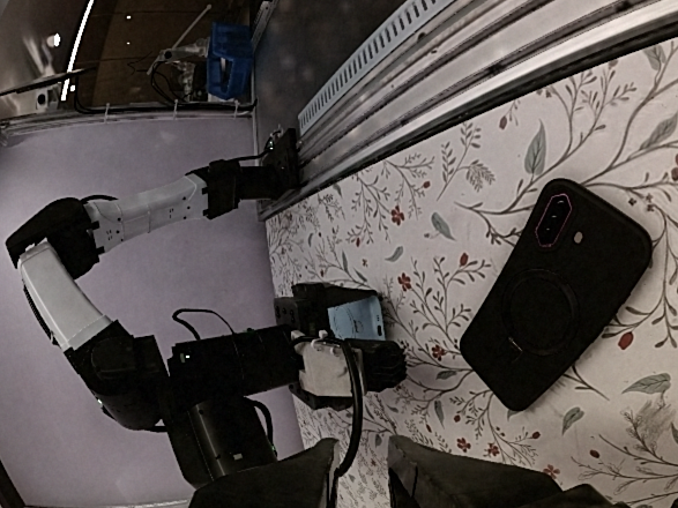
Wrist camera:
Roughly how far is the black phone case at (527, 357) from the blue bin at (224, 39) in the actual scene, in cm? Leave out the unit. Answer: 95.1
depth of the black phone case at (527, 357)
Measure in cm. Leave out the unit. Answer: 16.9
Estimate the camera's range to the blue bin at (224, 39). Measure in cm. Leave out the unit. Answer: 69.2
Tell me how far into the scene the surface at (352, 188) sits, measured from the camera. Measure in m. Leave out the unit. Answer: 0.355
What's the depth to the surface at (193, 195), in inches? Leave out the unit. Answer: 17.2
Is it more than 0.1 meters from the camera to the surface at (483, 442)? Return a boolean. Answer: true
